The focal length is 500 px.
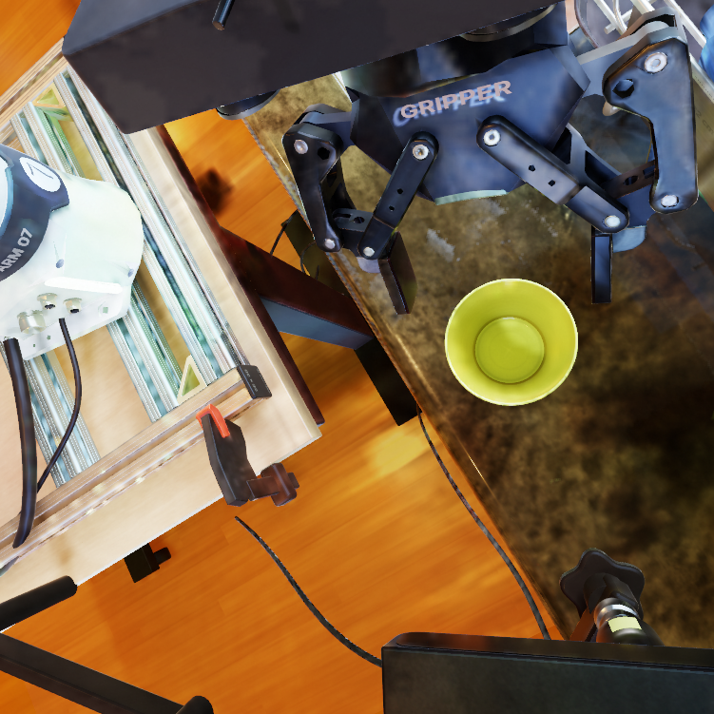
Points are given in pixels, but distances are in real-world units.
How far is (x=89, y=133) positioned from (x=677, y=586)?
2.304 feet

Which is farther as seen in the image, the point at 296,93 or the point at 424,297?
the point at 296,93

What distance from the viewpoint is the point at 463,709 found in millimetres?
166

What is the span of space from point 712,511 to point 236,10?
400 mm

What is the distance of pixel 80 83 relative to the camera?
0.576 metres

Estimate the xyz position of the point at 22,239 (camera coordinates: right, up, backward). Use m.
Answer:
(-0.280, 0.099, -0.417)

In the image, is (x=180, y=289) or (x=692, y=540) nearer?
(x=692, y=540)

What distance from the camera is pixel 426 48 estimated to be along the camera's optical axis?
0.141 meters

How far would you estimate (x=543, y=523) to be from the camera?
371 mm

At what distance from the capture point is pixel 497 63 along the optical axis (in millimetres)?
145

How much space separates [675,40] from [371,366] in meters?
1.110

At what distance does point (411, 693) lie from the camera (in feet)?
0.567

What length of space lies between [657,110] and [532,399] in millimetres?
173

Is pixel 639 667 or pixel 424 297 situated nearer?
pixel 639 667

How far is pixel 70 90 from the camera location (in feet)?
1.908

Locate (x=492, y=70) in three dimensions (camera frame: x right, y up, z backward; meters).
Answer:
(0.045, 0.094, -0.164)

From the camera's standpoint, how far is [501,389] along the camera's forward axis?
0.357 meters
